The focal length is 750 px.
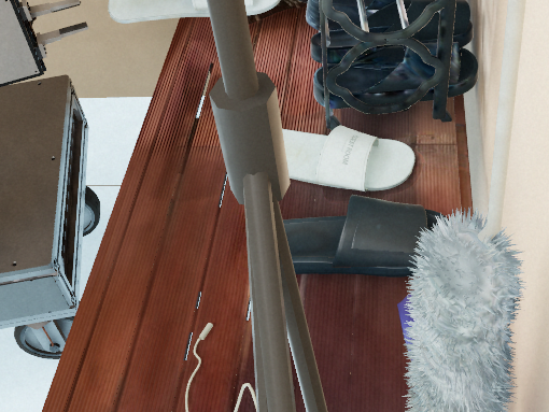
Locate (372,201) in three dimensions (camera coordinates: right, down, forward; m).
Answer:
(0.139, -0.006, 1.061)

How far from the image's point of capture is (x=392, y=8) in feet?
4.34

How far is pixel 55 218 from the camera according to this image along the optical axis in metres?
1.24

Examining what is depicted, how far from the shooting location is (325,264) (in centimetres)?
105.2

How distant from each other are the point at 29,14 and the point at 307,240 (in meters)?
0.55

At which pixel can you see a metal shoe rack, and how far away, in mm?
[444, 61], 1160 mm

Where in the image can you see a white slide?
(357, 152)

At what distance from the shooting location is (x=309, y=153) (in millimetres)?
1234

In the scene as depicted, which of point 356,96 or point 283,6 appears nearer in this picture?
point 356,96

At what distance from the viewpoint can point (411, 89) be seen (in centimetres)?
122.3

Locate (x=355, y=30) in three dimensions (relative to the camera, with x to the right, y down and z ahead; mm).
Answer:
(120, -260, 1113)

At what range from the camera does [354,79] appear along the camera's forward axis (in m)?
1.25

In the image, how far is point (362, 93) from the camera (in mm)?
1224

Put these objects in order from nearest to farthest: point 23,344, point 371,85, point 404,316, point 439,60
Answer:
point 404,316 < point 439,60 < point 371,85 < point 23,344

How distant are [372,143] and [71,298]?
56.2 centimetres

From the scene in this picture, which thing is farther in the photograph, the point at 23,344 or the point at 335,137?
the point at 23,344

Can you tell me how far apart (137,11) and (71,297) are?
0.48 metres

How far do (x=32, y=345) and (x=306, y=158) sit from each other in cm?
66.3

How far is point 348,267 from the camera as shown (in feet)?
3.45
